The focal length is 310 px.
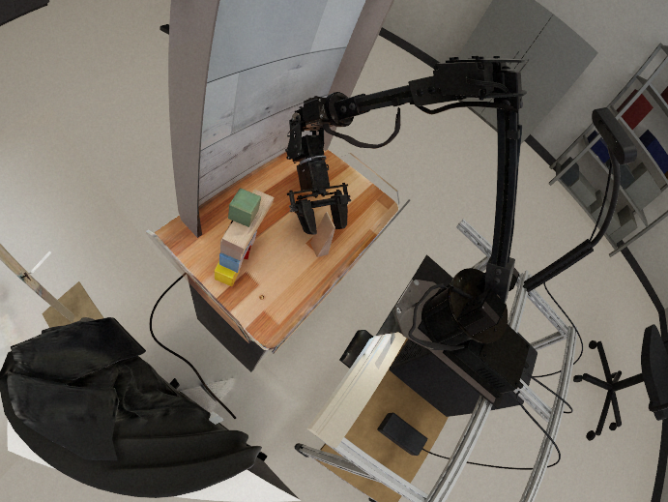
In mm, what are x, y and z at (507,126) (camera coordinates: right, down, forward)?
(166, -118, 251)

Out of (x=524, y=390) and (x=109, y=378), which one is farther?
(x=524, y=390)

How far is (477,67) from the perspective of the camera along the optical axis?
0.20 metres

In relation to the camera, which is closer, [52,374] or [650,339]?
[52,374]

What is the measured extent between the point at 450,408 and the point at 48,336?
36.25 inches

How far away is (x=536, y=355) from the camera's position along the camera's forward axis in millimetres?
649

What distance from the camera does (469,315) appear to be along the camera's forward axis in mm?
346

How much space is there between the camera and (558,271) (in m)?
0.52

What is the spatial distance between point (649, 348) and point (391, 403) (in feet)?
4.71

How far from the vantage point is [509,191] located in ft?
0.91

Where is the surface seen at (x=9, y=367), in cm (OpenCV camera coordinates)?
(-47.6, 17.2, 25.5)

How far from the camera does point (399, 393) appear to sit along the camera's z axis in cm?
80.7

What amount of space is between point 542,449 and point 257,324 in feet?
1.92

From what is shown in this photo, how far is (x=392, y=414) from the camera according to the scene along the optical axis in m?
0.73

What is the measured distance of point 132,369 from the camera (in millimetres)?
330

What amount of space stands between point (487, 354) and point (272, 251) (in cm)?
36.3

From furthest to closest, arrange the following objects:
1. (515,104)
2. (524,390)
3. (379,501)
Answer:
1. (379,501)
2. (524,390)
3. (515,104)

